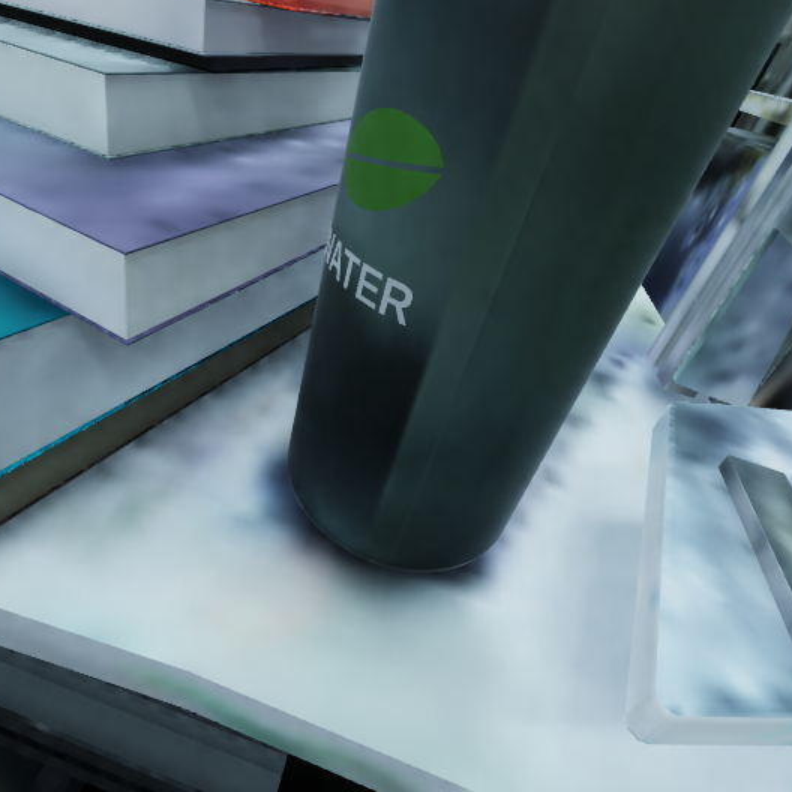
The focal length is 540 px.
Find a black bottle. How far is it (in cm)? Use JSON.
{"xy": [542, 144], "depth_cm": 9.3}
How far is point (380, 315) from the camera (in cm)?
12.3
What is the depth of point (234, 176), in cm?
16.1
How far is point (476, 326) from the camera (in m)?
0.113
